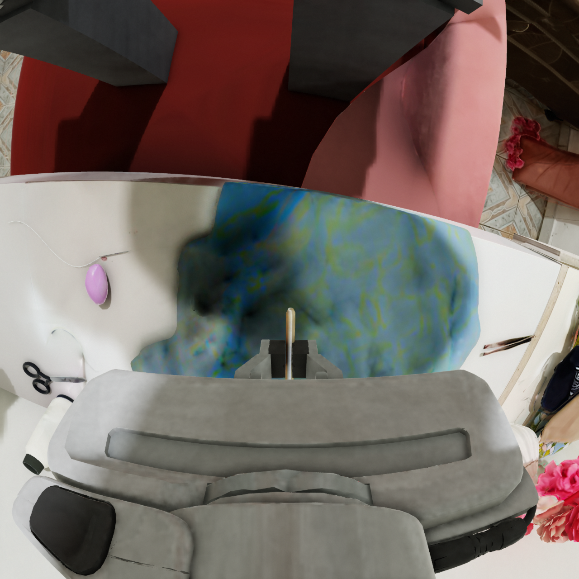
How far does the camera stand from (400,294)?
0.241 meters

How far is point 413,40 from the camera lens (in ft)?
0.729

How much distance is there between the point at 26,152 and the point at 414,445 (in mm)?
1033

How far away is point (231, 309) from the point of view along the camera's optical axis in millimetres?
232

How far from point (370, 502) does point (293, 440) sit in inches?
1.44

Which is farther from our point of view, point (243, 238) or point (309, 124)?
point (309, 124)

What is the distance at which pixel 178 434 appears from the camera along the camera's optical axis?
99 mm

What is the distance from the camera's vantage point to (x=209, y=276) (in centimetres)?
23.2

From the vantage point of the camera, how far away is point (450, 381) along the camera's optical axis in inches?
4.85

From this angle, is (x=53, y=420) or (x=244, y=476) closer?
(x=244, y=476)

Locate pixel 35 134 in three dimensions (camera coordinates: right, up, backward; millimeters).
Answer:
(-715, 436, -536)

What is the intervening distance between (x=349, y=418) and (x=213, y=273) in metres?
0.163

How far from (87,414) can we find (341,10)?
368 millimetres

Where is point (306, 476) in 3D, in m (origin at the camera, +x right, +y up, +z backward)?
(0.005, -0.053, -0.073)

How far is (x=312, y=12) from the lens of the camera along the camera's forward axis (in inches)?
8.31

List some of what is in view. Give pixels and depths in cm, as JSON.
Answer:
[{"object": "scissors", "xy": [66, 379], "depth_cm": 28.8}, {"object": "pink flower garland", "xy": [511, 146], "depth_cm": 95.6}, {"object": "tweezers", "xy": [511, 345], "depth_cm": 27.7}]

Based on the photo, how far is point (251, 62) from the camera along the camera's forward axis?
52.0 centimetres

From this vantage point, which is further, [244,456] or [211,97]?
[211,97]
